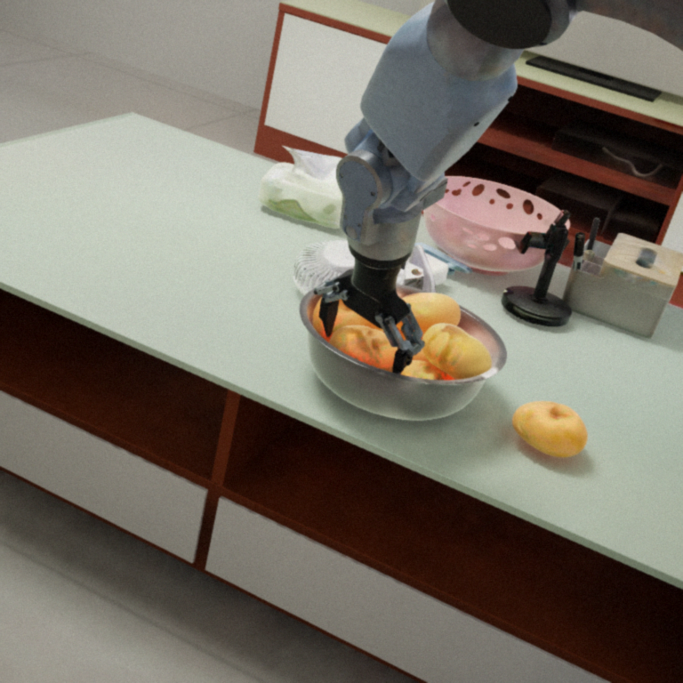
What's the camera's distance to the steel bowl at pixel (345, 370)?
It's about 1.13m away.
If I'm looking through this camera, how far away is the black phone stand at pixel (549, 313)?
1.52m.
If you measured straight from the desk organizer box at pixel (642, 292) to the steel bowl at pixel (345, 370) with a ruler, what would you get?
approx 0.63m
Range to the desk organizer box at pixel (642, 292)?
1.54m from the camera.
Note to self: check how much farther the spot at (353, 465) is from the camera than the spot at (349, 358).
by 0.30m
